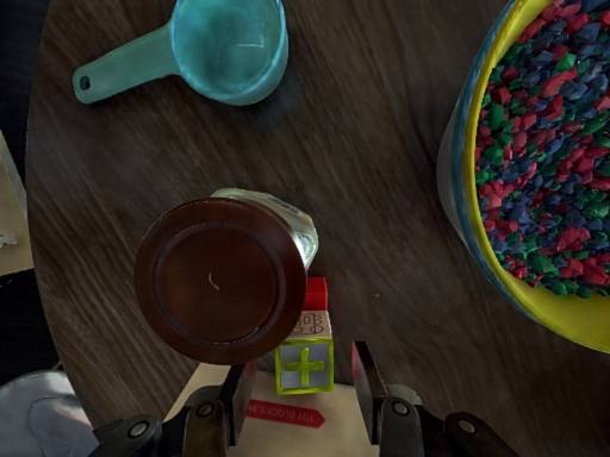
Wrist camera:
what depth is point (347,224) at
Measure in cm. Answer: Its depth is about 16.4 cm.
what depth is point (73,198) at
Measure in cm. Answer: Its depth is about 16.2 cm.
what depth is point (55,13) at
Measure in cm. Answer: Its depth is about 14.7 cm.
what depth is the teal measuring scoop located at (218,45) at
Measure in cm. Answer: Its depth is about 14.4 cm.
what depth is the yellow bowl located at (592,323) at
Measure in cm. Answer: Its depth is about 10.6 cm.
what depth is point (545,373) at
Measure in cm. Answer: Its depth is about 17.9 cm.
